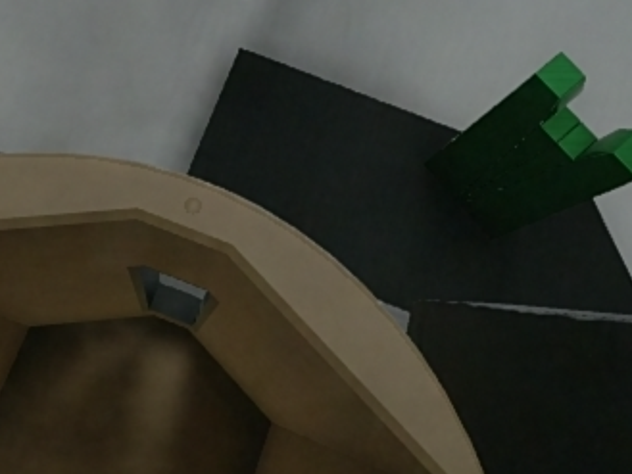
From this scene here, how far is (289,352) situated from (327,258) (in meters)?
0.012

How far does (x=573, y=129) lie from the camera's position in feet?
0.400

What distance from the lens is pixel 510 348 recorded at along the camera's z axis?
2.65 inches

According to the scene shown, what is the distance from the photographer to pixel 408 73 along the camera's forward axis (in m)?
0.177

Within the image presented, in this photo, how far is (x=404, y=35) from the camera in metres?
0.179

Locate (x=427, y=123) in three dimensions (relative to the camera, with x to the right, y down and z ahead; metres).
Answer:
(0.026, -0.028, 0.160)

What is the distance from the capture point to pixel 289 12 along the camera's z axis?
172 mm

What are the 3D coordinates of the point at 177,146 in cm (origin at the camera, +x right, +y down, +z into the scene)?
(-3.7, -2.3, 15.6)

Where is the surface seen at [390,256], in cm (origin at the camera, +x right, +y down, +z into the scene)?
(1.6, 0.4, 15.0)

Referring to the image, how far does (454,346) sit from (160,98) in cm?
10.9

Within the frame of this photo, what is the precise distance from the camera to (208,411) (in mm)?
121

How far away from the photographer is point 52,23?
155 mm

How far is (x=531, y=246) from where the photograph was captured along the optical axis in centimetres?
15.9

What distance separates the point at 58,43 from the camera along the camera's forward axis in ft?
0.507
